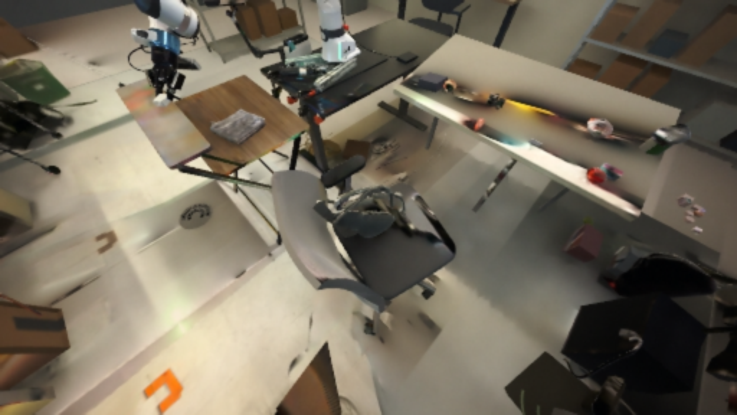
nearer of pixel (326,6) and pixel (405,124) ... Pixel (326,6)
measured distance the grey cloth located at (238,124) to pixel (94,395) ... 1.439 m
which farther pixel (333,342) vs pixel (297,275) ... Pixel (297,275)
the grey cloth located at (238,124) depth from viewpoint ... 1.008 m
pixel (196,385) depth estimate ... 1.086 m
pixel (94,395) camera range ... 1.060 m
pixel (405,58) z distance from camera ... 1.362 m
